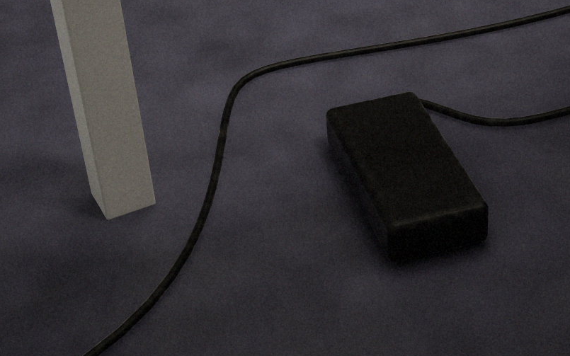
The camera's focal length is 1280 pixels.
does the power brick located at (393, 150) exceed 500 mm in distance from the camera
yes
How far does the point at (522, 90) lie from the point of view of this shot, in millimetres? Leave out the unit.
1065
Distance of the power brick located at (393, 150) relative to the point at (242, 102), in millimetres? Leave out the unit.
181
